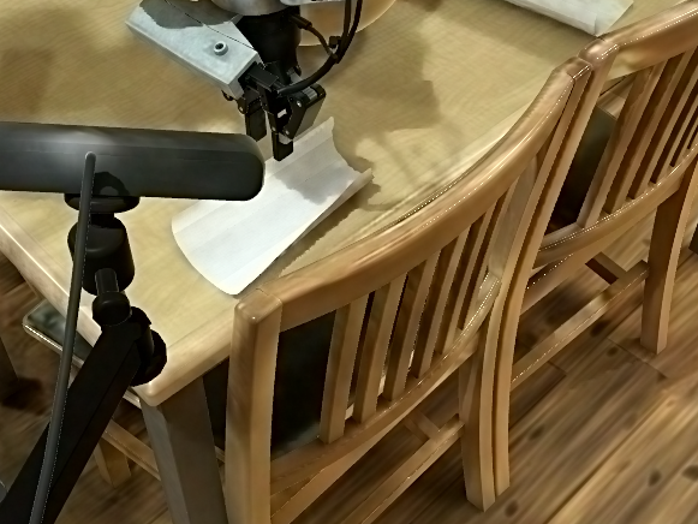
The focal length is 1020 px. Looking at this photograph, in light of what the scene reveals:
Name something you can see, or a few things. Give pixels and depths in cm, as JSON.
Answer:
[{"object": "chair", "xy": [273, 418], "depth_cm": 125.2}]

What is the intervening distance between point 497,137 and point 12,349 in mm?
1157

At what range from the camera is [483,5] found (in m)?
1.291

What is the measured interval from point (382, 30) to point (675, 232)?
705 mm

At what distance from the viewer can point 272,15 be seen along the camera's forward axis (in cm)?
85.4

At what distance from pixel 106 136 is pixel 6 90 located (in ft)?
2.417

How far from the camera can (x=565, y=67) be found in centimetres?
103.6

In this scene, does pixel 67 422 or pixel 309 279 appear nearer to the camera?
pixel 67 422

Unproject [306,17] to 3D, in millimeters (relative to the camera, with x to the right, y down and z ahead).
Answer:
(-47, -268, 1119)

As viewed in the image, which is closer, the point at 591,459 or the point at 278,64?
the point at 278,64

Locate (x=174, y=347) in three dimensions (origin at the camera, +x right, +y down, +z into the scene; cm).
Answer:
(-16.0, 7.9, 92.4)

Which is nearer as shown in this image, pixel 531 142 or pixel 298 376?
pixel 531 142

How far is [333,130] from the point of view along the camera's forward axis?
1131mm

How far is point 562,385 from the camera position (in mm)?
1853

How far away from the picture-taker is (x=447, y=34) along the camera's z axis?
4.102ft

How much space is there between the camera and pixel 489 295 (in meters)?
1.281

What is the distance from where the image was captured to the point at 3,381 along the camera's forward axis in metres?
1.785

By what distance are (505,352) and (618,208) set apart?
257 mm
